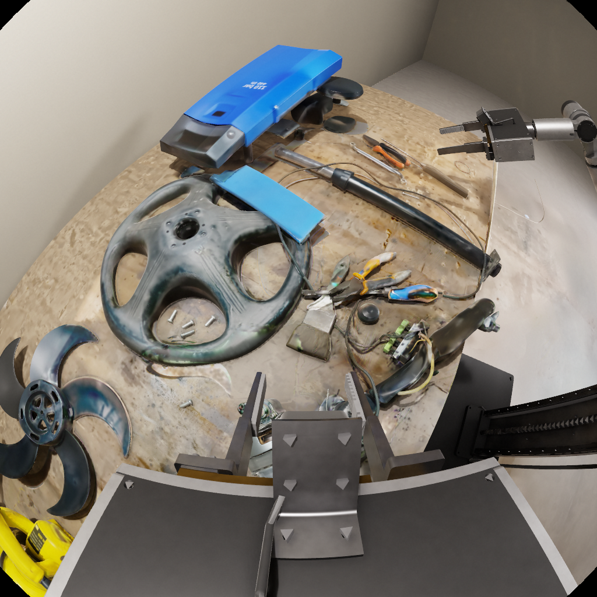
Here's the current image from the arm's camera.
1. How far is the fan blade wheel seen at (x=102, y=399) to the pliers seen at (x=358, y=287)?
~0.474 metres
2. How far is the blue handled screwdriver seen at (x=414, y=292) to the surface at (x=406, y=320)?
~0.052 metres
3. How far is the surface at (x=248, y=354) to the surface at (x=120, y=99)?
~0.918 metres
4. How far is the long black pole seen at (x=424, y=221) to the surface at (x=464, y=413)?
~0.622 metres
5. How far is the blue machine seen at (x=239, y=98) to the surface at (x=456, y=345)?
~0.623 metres
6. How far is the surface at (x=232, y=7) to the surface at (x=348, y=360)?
~1.343 metres
